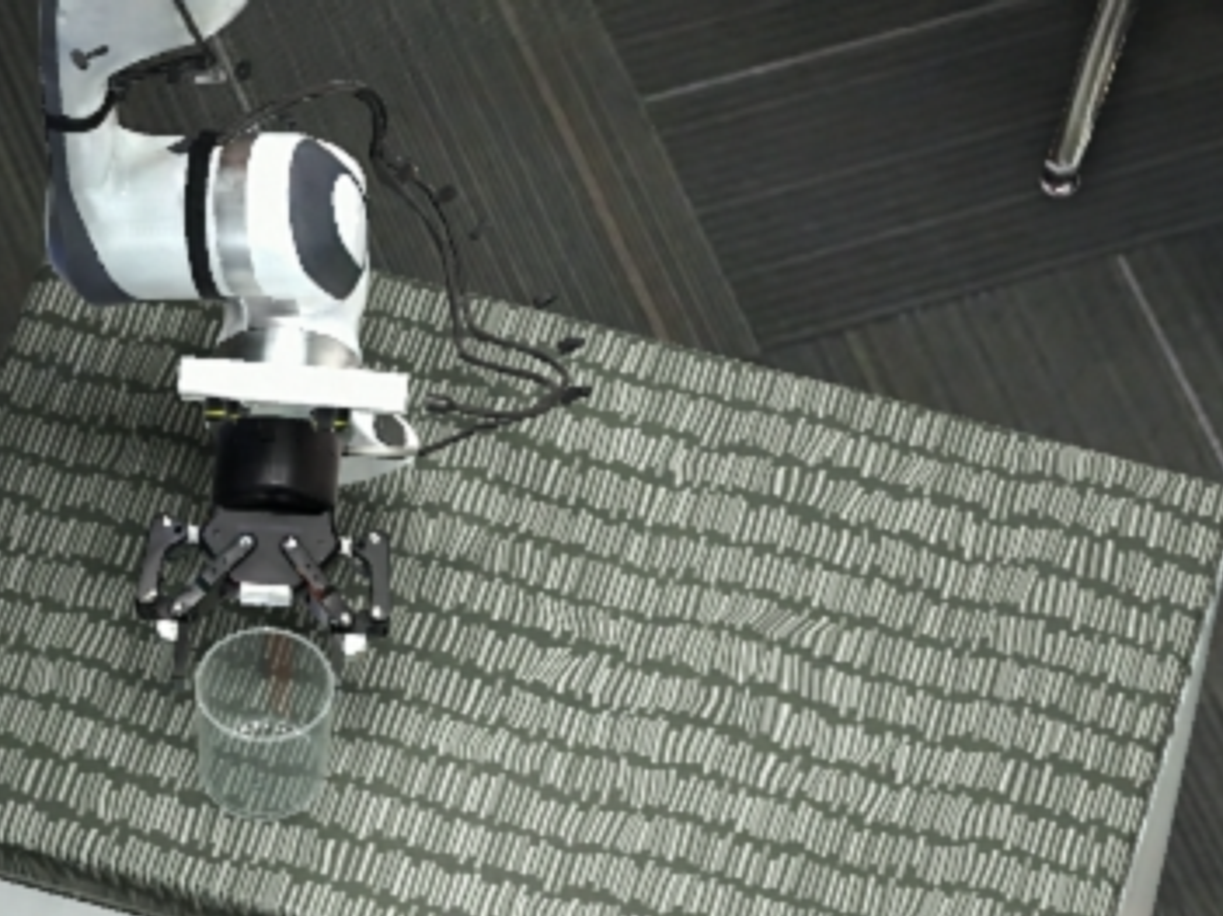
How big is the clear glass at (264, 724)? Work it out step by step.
Real size ≈ 11.5 cm
Edge pixels: (264, 626), (264, 821)
Apparent size = 821 − 626 = 195 px
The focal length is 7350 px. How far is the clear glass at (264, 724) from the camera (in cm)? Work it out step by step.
Depth = focal length × real size / apparent size = 7350 × 11.5 / 195 = 433.5 cm
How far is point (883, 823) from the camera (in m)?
4.34
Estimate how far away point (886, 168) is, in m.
5.37
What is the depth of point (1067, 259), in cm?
533.0
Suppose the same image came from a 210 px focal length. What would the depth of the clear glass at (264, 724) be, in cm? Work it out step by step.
Depth = focal length × real size / apparent size = 210 × 11.5 / 195 = 12.4 cm
